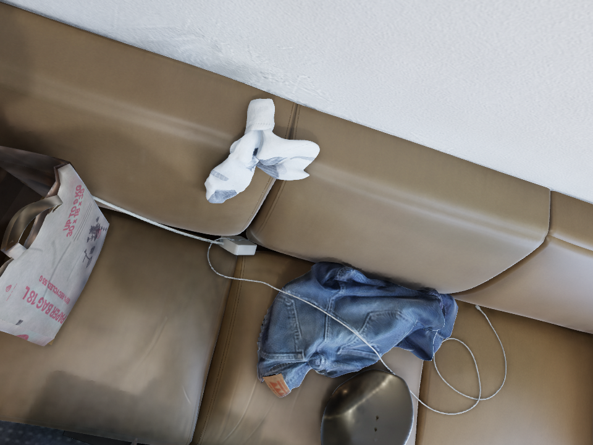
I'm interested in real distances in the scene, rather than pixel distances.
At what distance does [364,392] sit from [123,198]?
71.2cm

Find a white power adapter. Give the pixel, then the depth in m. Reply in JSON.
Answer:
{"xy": [244, 248], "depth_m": 1.271}

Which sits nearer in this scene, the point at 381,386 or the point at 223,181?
the point at 223,181

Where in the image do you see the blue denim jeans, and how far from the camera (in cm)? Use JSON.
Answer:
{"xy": [377, 300], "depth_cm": 117.9}

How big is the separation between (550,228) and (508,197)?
116 mm

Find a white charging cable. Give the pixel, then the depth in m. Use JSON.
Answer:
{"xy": [479, 398], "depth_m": 1.323}

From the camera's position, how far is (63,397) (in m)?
1.102

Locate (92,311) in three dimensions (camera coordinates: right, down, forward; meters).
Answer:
(-0.464, 0.203, 1.128)

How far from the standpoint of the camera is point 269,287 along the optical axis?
4.166 feet

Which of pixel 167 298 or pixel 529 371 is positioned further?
pixel 529 371

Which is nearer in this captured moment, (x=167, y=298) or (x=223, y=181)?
(x=223, y=181)

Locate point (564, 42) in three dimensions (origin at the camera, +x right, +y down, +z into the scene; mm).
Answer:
(332, -223, 594)

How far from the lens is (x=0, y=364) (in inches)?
42.35

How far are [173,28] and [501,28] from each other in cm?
49.0

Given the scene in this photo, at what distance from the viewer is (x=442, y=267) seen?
1.130 m

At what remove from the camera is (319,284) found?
115.4cm

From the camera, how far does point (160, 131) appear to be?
2.827ft

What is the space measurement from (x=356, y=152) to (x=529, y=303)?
0.649 m

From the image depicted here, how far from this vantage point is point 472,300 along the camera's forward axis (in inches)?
51.43

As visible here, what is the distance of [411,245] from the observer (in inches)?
41.87
